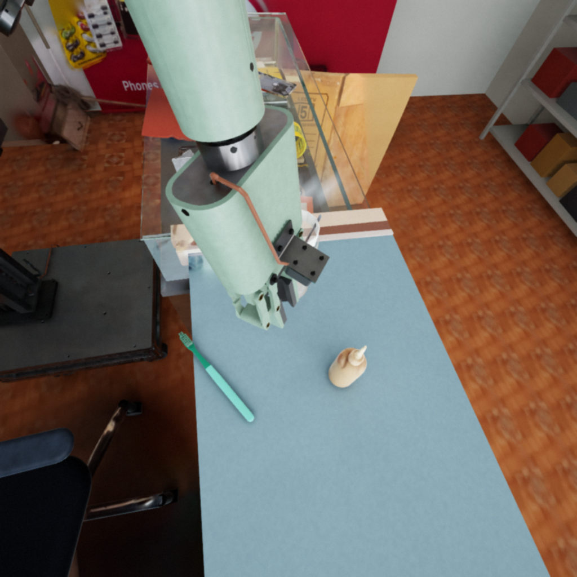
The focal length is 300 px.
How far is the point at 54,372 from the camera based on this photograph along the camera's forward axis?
1161 mm

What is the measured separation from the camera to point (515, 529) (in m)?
0.377

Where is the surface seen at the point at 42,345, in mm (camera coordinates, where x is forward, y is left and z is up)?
(1111, 900, -209)

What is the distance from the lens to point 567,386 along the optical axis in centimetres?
155.4

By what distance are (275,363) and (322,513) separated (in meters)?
0.193

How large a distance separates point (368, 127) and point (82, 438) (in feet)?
6.402

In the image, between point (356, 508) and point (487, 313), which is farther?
point (487, 313)

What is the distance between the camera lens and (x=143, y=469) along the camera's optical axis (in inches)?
49.40

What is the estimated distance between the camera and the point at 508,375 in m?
1.560

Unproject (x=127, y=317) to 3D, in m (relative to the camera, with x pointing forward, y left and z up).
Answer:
(1.186, 0.629, -0.113)

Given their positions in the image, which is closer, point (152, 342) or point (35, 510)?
point (35, 510)

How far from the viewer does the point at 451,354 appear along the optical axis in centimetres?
159.5

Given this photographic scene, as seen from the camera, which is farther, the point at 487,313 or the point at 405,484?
the point at 487,313

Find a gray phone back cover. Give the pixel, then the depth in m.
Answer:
(268, 80), 0.877 m

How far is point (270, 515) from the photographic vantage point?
367 mm

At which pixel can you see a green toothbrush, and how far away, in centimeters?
[230,394], 42.6 centimeters

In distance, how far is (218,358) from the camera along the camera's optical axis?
0.457 meters

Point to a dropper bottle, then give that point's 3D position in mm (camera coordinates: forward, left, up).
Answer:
(344,378), at (404, -74, -121)

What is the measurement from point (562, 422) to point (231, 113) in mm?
2020

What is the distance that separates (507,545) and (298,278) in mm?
430
